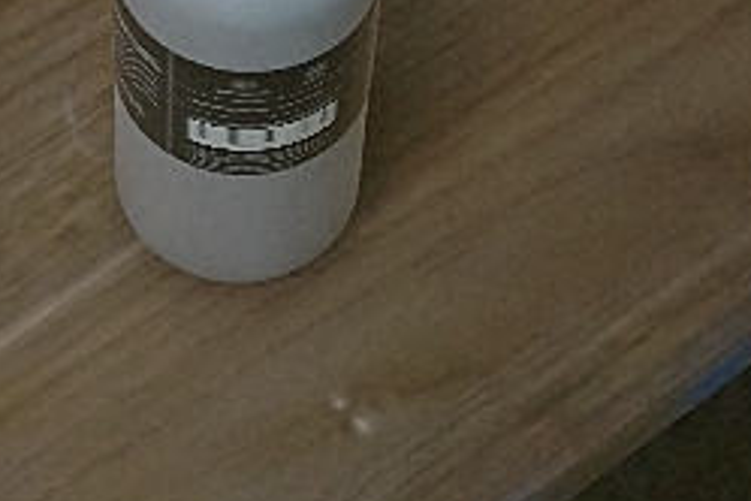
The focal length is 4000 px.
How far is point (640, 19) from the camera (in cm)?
102.4
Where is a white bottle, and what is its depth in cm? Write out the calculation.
Position in the image: (194, 188)
Edge pixels: (111, 52), (373, 63)
Size in the image = sqrt((373 - 111)**2 + (63 - 52)**2) = 262 px
Physical size ~ 6.0 cm
Depth = focal length * physical size / size in the image = 4000 * 6.0 / 262 = 91.6 cm
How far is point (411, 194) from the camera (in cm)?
100.2
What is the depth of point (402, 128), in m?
1.01
